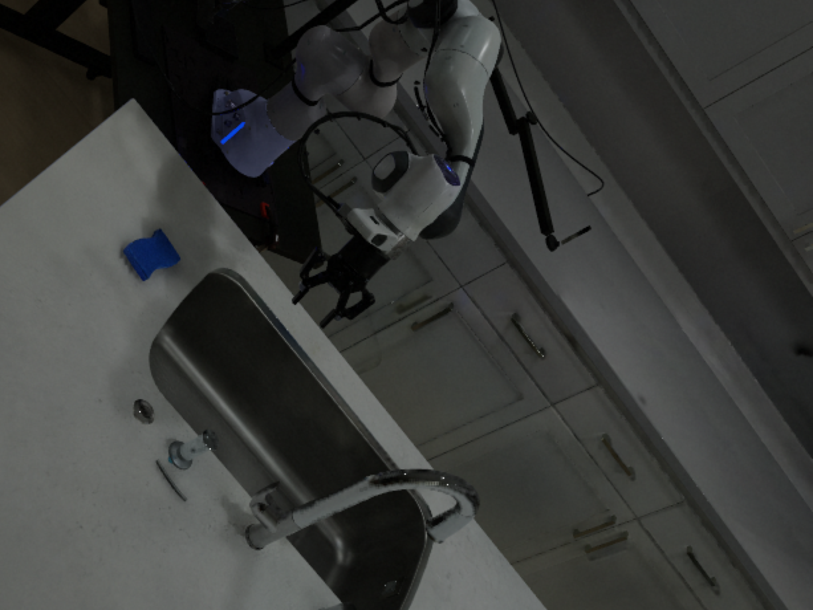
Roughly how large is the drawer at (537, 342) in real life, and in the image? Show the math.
Real size: about 47.3 cm
Edges: (485, 273), (575, 393)
Size in the image = sqrt((575 - 485)^2 + (393 - 273)^2) = 150 px
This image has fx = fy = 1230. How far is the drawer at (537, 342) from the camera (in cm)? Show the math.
Depth = focal length * real size / size in the image = 1230 * 47.3 / 150 = 387.9 cm
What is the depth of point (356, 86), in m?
2.578
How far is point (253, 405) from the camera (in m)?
2.634
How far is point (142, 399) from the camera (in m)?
2.117
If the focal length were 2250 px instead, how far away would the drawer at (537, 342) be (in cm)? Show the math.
Depth = focal length * real size / size in the image = 2250 * 47.3 / 150 = 709.5 cm
